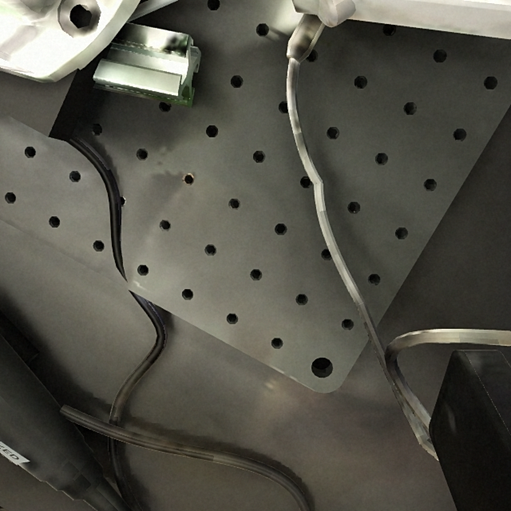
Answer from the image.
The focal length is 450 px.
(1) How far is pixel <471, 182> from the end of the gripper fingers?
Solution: 182 mm.
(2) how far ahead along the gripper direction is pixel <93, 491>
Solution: 68 mm.
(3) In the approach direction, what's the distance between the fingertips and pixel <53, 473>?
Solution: 67 mm.
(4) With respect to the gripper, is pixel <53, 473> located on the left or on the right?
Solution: Left.
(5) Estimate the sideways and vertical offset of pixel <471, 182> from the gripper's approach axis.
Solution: Right 117 mm; down 23 mm.
